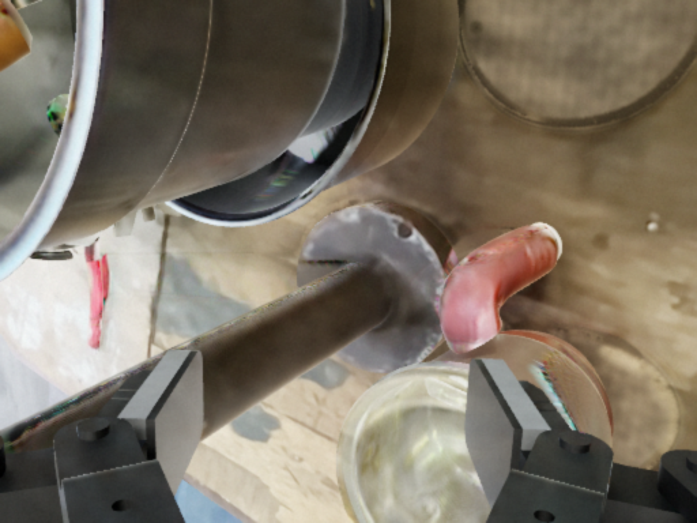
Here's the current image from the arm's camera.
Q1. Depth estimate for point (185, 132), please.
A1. Roughly 6.0 in from the viewpoint.

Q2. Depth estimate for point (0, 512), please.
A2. Roughly 3.8 in from the viewpoint.

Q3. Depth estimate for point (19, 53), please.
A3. Roughly 6.9 in from the viewpoint.

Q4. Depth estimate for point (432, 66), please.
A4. Roughly 9.7 in from the viewpoint.

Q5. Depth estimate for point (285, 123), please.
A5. Roughly 7.6 in from the viewpoint.

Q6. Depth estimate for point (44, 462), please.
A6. Roughly 4.1 in from the viewpoint.

